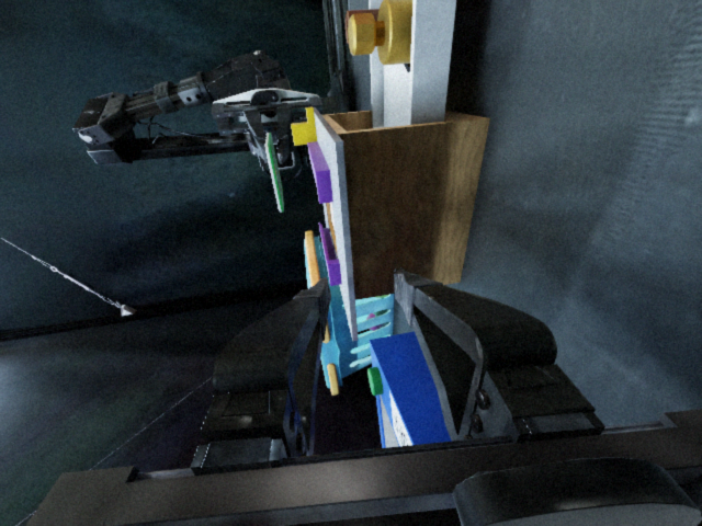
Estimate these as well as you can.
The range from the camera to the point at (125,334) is 76.5cm.
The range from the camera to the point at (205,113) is 70.6cm.
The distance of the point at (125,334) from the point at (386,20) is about 93.9cm.
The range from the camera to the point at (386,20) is 15.4cm.
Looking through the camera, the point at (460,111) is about 19.3cm away.
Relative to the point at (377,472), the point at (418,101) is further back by 10.1cm.
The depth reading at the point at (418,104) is 15.9cm.
